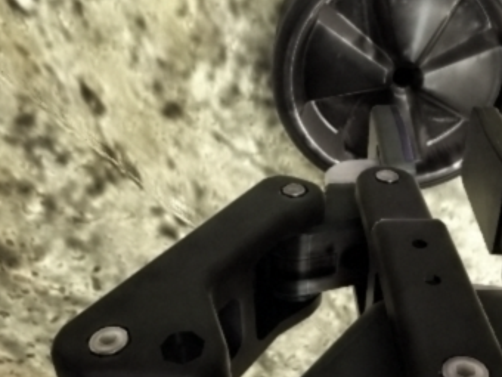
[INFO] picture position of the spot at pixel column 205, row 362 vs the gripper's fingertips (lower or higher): Lower
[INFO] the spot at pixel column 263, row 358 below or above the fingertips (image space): Below
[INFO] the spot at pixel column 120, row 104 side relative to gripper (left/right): Left
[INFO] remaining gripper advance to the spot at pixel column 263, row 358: 3 inches
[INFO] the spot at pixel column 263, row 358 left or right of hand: Left
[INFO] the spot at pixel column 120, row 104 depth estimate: 10 inches
